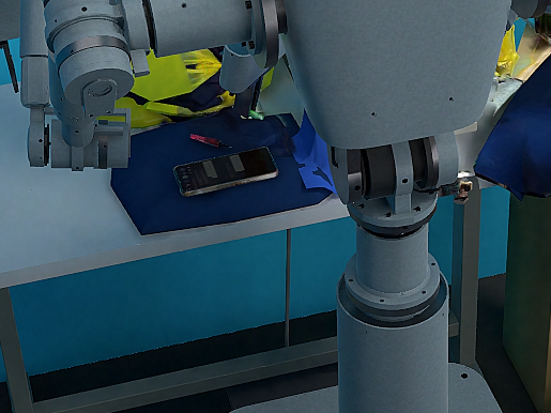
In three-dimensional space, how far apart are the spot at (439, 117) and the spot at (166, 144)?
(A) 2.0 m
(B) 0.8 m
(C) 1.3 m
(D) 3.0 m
(B)
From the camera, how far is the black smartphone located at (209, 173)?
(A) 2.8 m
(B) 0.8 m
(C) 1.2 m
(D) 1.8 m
(A)
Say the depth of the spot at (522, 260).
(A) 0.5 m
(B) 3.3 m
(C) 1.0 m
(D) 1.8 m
(B)
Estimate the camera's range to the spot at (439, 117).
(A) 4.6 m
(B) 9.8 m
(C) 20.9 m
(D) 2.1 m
(D)
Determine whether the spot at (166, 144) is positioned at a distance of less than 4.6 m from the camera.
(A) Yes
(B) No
(A)
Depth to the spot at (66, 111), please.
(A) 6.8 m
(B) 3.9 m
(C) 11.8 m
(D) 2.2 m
(D)
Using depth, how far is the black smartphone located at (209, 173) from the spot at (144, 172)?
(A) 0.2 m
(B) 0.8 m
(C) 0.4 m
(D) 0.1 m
(D)
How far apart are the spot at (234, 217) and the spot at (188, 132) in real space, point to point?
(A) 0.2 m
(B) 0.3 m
(A)
